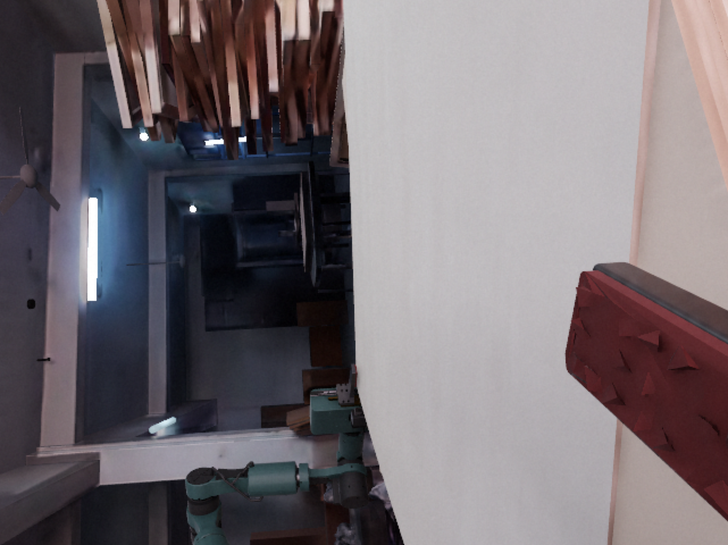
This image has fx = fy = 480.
Give the end-effector-frame move to the point at (713, 517), all three parts. (Unit: mm) Answer: 109 millimetres right, 68 millimetres down, 25 millimetres forward.
Give the end-effector-frame move to the point at (651, 153), all three parts. (Unit: mm) Answer: 106 millimetres right, 17 millimetres up, 71 millimetres forward.
Give the end-effector-frame move to the point at (646, 69), all three parts. (Unit: mm) Answer: 103 millimetres right, 40 millimetres up, 76 millimetres forward.
